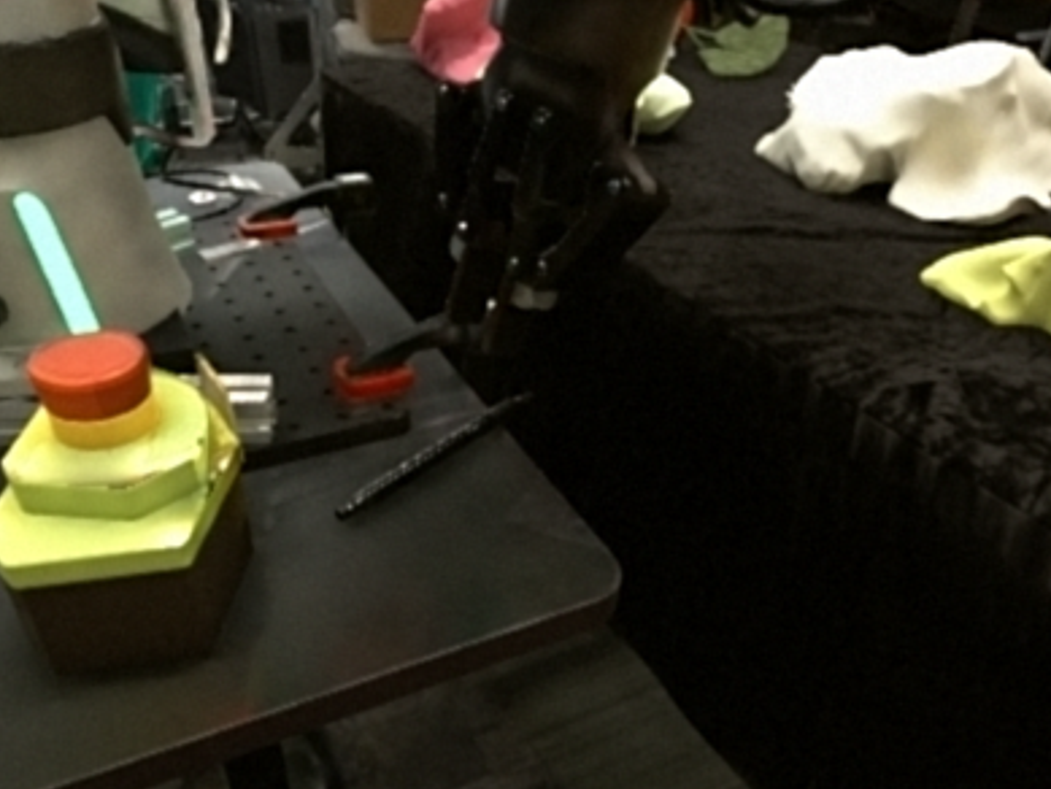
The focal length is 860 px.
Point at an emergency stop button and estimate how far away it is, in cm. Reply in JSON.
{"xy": [71, 552], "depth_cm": 29.6}
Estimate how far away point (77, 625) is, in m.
0.32
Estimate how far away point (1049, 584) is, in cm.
36.7
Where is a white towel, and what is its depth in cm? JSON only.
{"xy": [965, 160], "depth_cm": 63.1}
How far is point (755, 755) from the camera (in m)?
0.58
